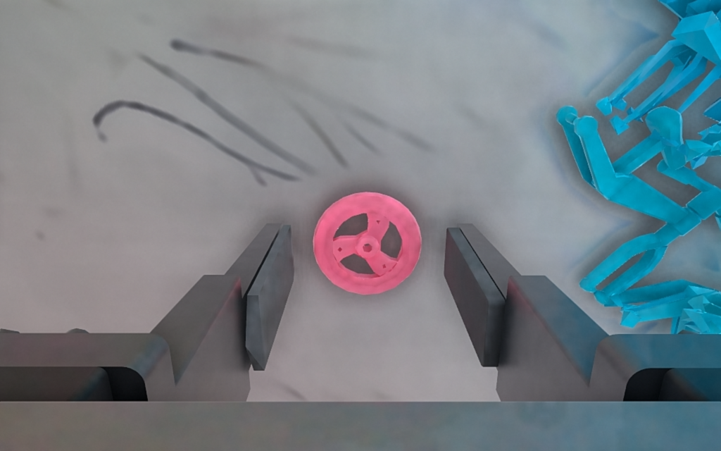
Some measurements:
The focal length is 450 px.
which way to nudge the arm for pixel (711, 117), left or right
right

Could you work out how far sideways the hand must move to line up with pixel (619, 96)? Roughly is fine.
right: 6 cm

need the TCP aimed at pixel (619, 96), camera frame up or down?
up

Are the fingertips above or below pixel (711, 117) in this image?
below

